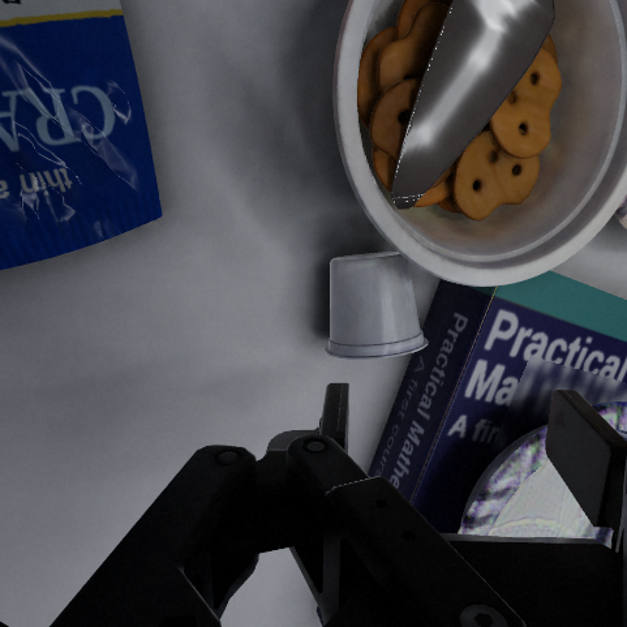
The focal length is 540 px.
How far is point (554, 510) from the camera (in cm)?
31.4
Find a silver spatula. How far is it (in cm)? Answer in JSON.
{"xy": [511, 14], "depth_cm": 22.5}
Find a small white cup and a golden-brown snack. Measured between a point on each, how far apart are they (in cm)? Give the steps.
Small white cup: pixel (360, 327), depth ≈ 24.5 cm
Golden-brown snack: pixel (528, 104), depth ≈ 25.3 cm
Difference in the image plane ≈ 13.0 cm
Depth difference = 25.3 − 24.5 = 0.8 cm
Straight-line distance = √(difference in the image plane² + depth difference²) = √(13.0² + 0.8²) = 13.0 cm
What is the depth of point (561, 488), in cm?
31.1
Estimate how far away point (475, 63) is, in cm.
23.0
